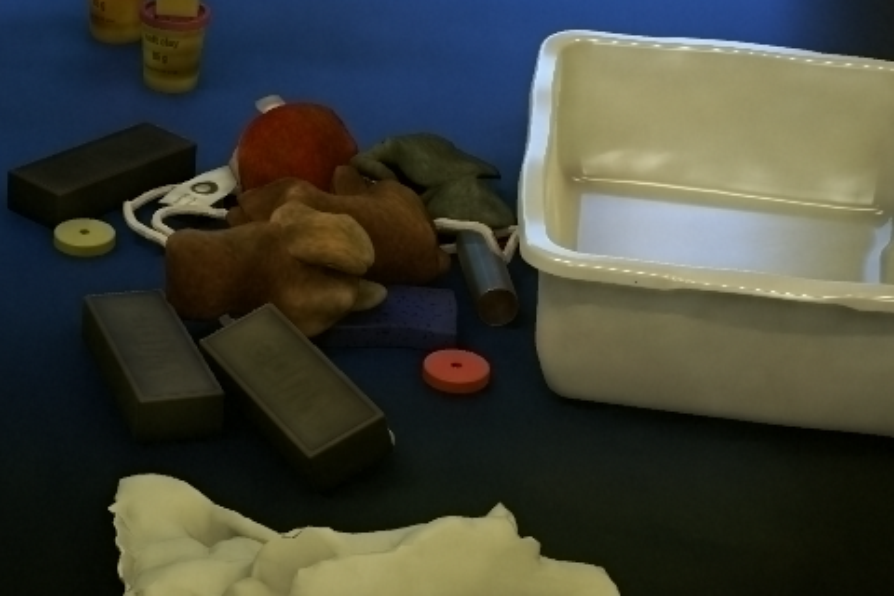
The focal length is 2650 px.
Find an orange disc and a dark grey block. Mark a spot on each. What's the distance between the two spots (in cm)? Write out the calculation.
Orange disc: at (446, 371), depth ≈ 151.4 cm
Dark grey block: at (313, 421), depth ≈ 140.2 cm
Gap across the image ≈ 7.7 cm
Depth gap = 151.4 - 140.2 = 11.2 cm
Total distance = √(gap across the image² + depth gap²) = √(7.7² + 11.2²) = 13.6 cm
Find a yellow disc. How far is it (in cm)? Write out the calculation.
Pixel: (69, 237)
Edges: (54, 237), (115, 237)
Apparent size = 115 - 54 = 61 px
Actual size ≈ 3.8 cm
Distance from the camera = focal length × actual size / apparent size = 2650 × 3.8 / 61 = 165.1 cm
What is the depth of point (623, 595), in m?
1.326
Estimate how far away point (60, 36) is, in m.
1.985
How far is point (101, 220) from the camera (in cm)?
169.1
